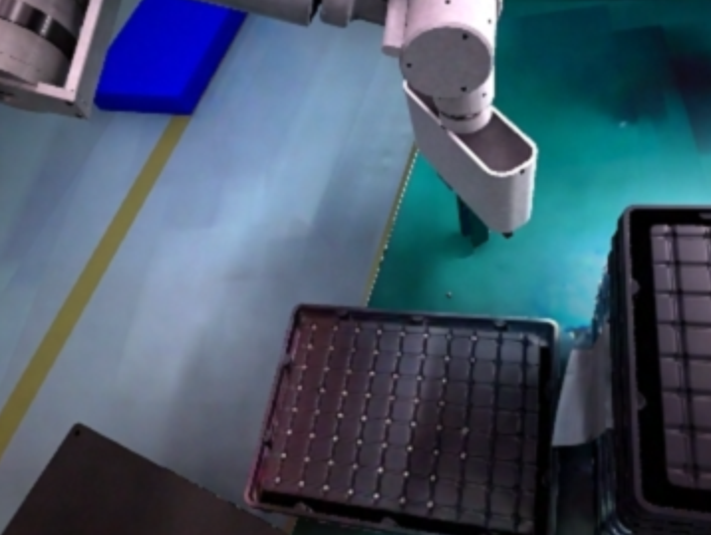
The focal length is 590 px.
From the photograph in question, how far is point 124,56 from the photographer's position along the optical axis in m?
2.161

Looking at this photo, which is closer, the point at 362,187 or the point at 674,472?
the point at 674,472

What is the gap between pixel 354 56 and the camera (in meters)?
2.030

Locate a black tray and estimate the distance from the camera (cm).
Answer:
(499, 504), 51.6 cm

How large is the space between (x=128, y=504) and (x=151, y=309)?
691 mm

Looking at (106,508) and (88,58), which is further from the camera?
(106,508)

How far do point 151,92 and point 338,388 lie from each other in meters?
1.711

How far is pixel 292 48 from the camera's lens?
2.128 m

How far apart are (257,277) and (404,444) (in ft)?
3.681

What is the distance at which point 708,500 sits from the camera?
355 millimetres

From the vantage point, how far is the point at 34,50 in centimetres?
34.9

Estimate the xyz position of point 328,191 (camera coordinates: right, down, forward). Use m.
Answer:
(-0.078, -0.219, 1.736)

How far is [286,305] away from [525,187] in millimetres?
1101

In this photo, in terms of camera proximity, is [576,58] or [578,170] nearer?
[578,170]

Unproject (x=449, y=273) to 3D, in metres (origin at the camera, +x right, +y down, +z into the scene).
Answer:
(0.109, 0.007, 0.691)

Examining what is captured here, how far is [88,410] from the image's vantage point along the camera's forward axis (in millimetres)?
1519

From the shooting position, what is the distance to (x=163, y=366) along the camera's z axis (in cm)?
154.0

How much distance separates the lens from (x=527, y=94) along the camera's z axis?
81.2 centimetres
